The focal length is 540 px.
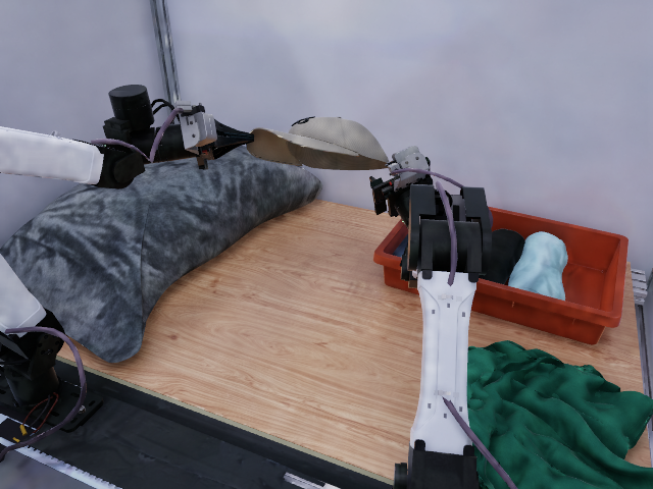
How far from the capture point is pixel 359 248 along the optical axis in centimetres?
121.5

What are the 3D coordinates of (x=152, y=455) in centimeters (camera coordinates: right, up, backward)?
(-24.1, -29.3, -75.2)

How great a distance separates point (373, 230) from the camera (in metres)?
1.28

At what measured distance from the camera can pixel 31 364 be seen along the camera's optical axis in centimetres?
76.6

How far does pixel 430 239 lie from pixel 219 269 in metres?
0.63

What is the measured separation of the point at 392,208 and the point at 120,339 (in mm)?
519

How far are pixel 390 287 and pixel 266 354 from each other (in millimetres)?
298

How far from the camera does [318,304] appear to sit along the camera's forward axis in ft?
3.42

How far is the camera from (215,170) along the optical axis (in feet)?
3.96

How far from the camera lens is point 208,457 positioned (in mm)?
749

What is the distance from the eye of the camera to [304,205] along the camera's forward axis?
1370 mm

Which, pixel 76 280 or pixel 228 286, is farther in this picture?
pixel 228 286

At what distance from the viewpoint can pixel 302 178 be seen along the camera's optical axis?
4.355ft

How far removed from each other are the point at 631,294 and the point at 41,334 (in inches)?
41.25

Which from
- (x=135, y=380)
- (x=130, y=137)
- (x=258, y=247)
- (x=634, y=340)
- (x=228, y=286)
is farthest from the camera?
(x=258, y=247)

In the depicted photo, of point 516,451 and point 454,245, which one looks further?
point 516,451

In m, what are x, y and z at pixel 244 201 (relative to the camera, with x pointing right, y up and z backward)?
(-0.184, 0.097, -1.213)
